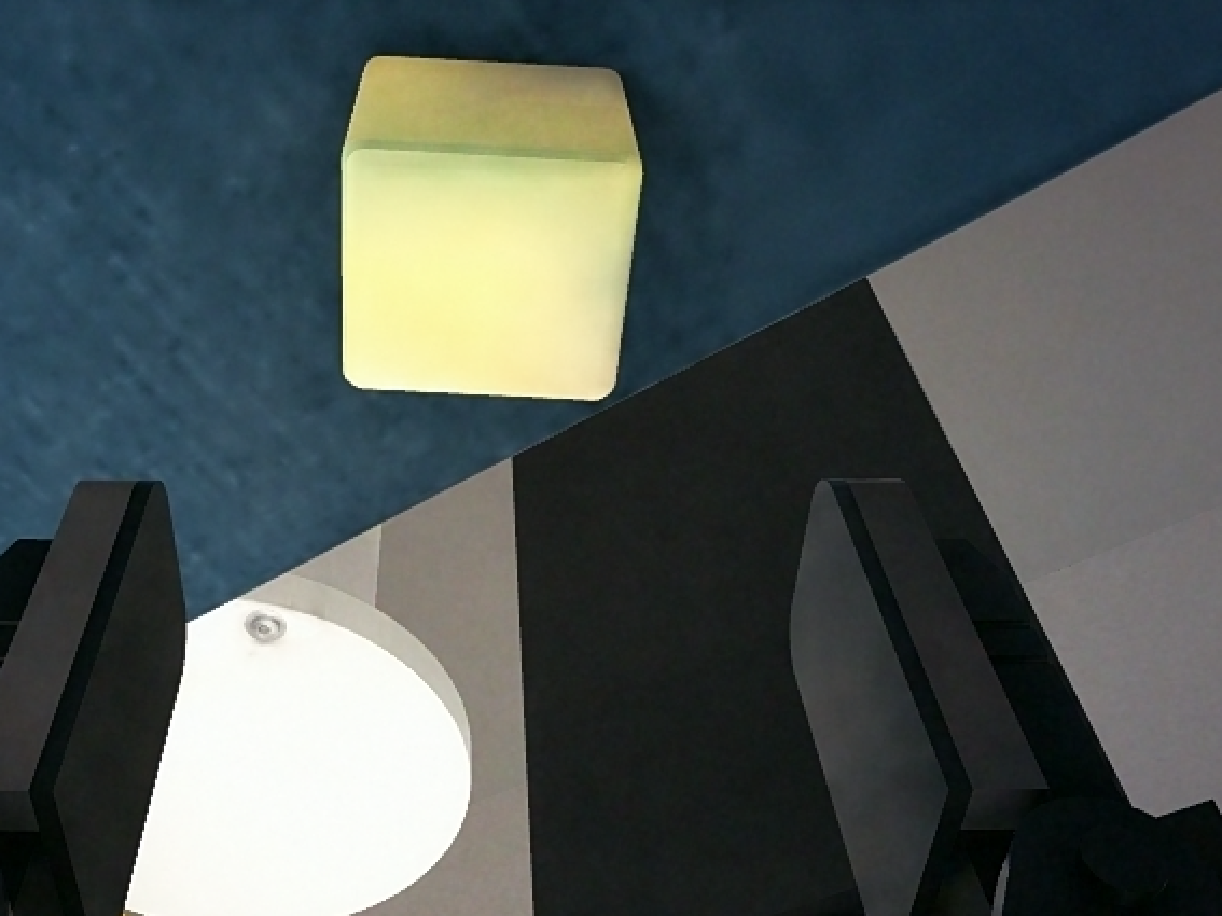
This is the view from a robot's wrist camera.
Would the yellow cube at column 475, row 274 go between two walls 2 centimeters apart?
a: Yes
b: No
b
